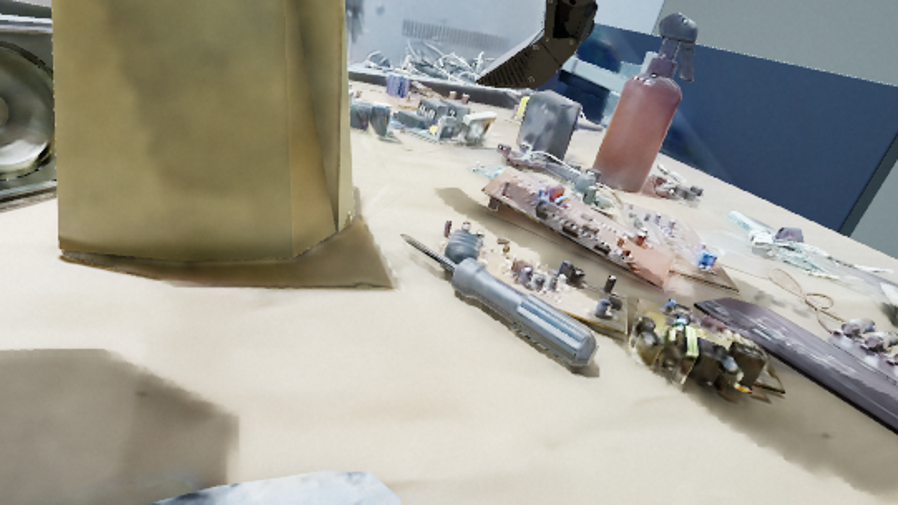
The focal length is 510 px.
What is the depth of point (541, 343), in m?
0.258
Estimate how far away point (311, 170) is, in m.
0.281
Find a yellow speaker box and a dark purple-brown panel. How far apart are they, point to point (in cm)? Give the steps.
Yellow speaker box: at (221, 118), depth ≈ 23.8 cm
Dark purple-brown panel: at (799, 341), depth ≈ 32.8 cm
Offset across the image ≈ 36.9 cm
Depth offset = 32.8 − 23.8 = 9.0 cm
Distance = √(offset across the image² + depth offset²) = √(36.9² + 9.0²) = 38.0 cm
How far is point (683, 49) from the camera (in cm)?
54.3
